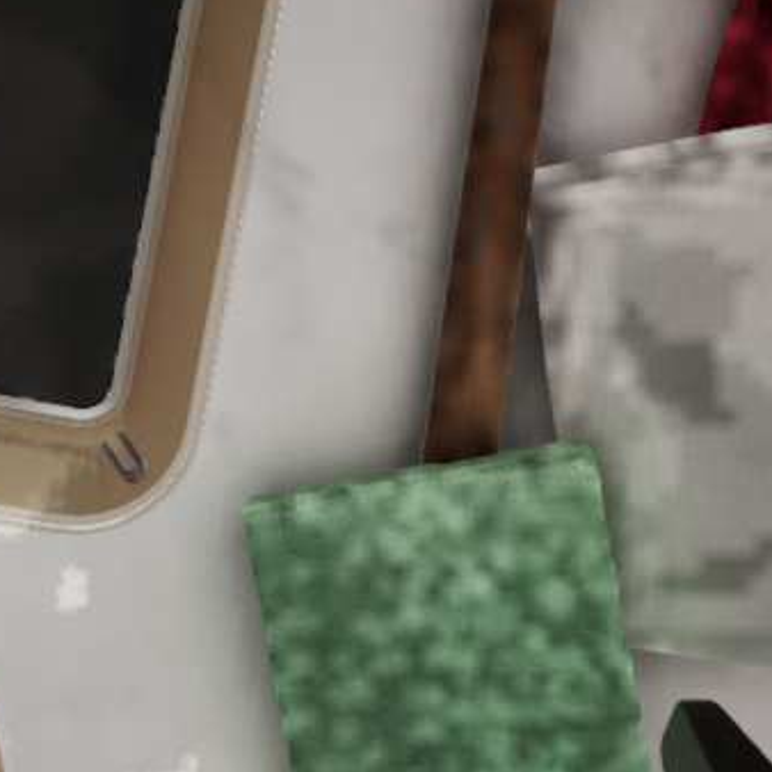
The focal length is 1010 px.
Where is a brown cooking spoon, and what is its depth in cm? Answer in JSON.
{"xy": [510, 60], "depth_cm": 20.4}
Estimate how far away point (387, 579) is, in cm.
19.6
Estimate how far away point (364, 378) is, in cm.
21.7
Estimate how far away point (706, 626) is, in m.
0.202
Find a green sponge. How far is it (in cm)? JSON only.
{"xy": [462, 688], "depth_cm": 19.6}
